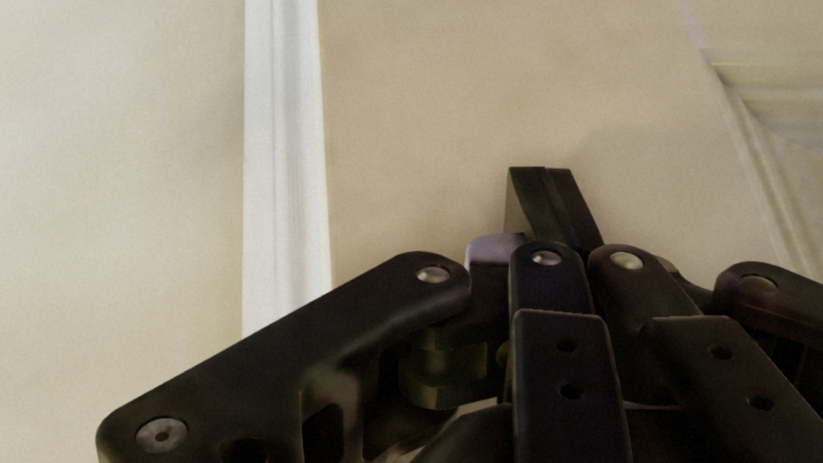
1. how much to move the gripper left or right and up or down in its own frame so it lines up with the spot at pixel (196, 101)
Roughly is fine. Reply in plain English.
To line the gripper up with the spot at pixel (196, 101) in its own frame, it should move 0.17 metres to the left and 0.10 metres down.
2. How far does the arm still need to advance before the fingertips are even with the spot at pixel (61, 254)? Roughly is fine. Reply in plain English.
It's 0.29 metres.
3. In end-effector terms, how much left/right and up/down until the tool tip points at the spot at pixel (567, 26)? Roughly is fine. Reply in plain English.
About 0.02 metres to the right and 0.03 metres up.
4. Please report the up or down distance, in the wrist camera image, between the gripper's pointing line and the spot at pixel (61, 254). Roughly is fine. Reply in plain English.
About 0.17 metres down.
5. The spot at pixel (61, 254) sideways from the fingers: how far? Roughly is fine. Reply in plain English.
Best guess: 0.24 metres to the left.
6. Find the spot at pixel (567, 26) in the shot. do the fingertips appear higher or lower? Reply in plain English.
The fingertips are lower in the shot.
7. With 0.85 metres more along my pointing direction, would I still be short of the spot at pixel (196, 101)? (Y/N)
N
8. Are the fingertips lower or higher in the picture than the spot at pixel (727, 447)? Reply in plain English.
In the picture, the fingertips appear higher than the spot at pixel (727, 447).
